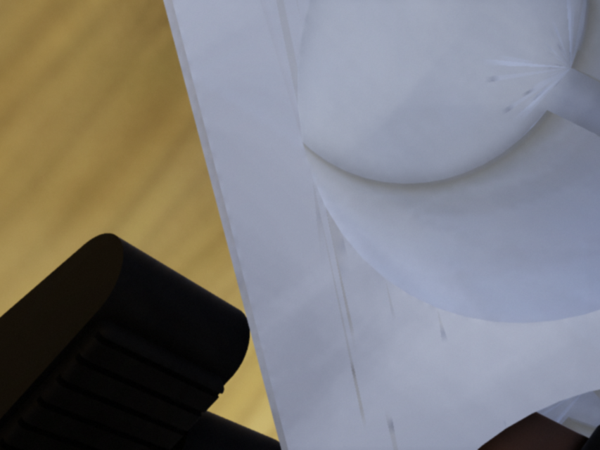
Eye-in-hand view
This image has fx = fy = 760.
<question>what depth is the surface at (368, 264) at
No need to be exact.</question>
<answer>0.08 m</answer>
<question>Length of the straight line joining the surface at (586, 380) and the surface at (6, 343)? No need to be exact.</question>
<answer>0.07 m</answer>
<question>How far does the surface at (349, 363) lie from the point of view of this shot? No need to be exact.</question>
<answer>0.08 m</answer>
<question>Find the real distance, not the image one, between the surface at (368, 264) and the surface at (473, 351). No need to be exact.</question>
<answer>0.02 m</answer>
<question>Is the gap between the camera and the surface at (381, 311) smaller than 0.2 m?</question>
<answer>yep</answer>
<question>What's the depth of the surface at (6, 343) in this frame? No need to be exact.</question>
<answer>0.10 m</answer>
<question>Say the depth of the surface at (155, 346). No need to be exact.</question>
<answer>0.09 m</answer>
